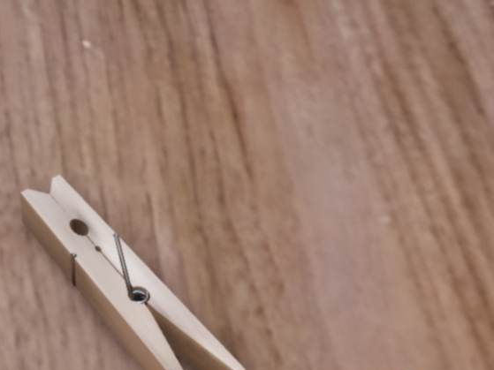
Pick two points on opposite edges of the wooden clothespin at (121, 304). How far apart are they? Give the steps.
True size ≈ 1.6 cm
Edges: (102, 320), (156, 276)
Size in pixels = √((156 − 102)² + (320 − 276)²) = 70 px
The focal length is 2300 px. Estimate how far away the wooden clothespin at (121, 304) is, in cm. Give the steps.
Distance from the camera = focal length × true size ÷ size in pixels = 2300 × 1.6 ÷ 70 = 52.6 cm
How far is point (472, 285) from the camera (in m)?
0.51
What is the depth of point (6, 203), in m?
0.53
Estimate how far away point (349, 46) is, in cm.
56.7
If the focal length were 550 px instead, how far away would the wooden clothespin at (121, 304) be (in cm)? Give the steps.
Distance from the camera = focal length × true size ÷ size in pixels = 550 × 1.6 ÷ 70 = 12.6 cm
